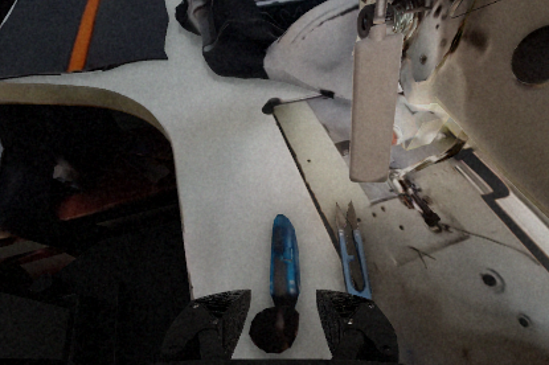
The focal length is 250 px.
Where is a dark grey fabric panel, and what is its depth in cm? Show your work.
Pixel: (107, 33)
Edge pixels: (0, 30), (167, 15)
Apparent size = sqrt((167 - 0)^2 + (30 - 15)^2) = 168 px
Physical size ≈ 31.0 cm
Depth = focal length * physical size / apparent size = 250 * 31.0 / 168 = 46.1 cm
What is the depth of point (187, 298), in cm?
70.6
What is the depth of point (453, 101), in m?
0.15
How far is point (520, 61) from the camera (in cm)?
11.0
